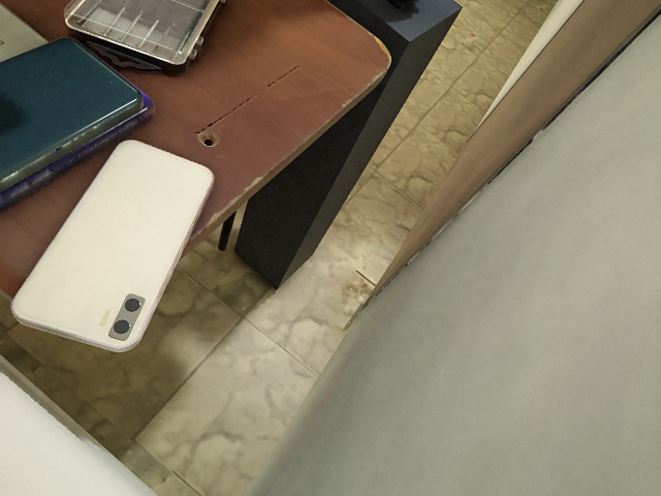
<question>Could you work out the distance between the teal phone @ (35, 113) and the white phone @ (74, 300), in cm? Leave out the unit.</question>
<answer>11.7</answer>
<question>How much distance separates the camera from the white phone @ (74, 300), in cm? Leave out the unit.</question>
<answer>22.2</answer>
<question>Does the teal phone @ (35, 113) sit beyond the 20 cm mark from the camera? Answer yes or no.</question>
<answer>yes</answer>
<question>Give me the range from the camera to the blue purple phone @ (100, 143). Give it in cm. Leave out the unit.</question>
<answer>27.1</answer>
